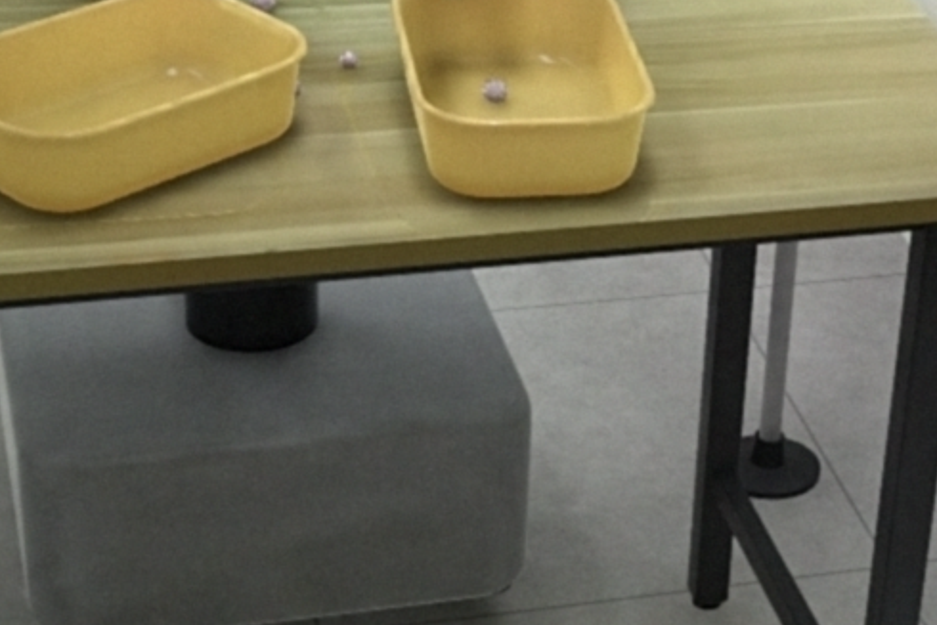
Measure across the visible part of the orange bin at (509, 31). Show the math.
Physical size ≈ 16.8 cm
Edge pixels: (409, 90), (650, 81)
Size in the image = √((650 - 409)² + (90 - 81)²) = 241 px
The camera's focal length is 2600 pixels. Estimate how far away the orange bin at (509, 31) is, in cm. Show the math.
Distance = focal length · physical size / size in the image = 2600 · 16.8 / 241 = 181.2 cm
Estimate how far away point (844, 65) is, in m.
2.024
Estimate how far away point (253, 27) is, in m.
1.874
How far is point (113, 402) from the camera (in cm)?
241.1
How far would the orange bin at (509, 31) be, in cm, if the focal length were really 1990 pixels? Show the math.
Distance = focal length · physical size / size in the image = 1990 · 16.8 / 241 = 138.7 cm
